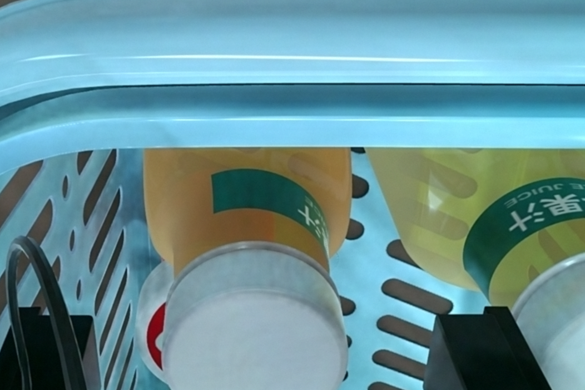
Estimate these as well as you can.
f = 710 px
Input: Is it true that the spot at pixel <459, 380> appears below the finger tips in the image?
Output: yes
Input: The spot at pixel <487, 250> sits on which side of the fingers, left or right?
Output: right
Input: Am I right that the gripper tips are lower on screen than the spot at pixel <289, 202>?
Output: yes
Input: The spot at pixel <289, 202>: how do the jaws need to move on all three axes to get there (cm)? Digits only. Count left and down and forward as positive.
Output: [-0.7, -1.5, 2.3]
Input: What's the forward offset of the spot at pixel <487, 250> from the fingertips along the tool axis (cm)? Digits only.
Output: 2.3
